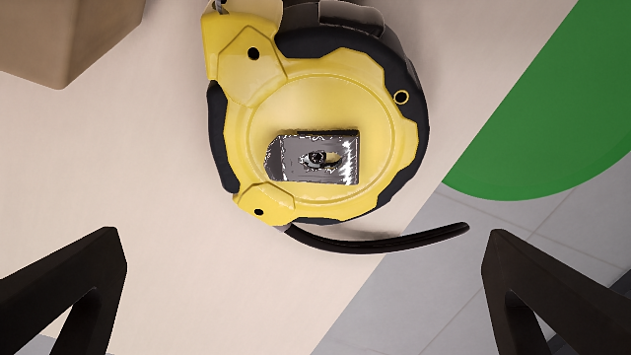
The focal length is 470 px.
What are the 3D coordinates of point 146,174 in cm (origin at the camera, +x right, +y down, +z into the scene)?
(-8.5, -0.2, 23.8)

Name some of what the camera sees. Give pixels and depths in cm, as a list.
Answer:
- yellow tape measure (314, 77): 16.5 cm

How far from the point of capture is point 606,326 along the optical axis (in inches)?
2.77

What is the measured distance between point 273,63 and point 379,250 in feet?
0.42

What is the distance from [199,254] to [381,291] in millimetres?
1131

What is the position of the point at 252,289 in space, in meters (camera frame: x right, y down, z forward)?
(-0.037, 0.067, 0.283)

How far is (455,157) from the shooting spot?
0.23 meters

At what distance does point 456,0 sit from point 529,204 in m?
1.09

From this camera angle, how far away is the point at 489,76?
0.686 ft

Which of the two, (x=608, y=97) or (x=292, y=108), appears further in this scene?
(x=608, y=97)

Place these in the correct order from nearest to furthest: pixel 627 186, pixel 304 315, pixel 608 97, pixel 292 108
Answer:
pixel 292 108 < pixel 304 315 < pixel 608 97 < pixel 627 186

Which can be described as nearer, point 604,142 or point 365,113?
point 365,113

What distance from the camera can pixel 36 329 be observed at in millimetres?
82

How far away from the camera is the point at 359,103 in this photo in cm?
17.1

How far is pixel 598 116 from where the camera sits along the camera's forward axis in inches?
20.65

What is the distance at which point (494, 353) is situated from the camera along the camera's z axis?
148.7 centimetres

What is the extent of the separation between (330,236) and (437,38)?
117 millimetres

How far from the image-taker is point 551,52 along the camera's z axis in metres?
0.49
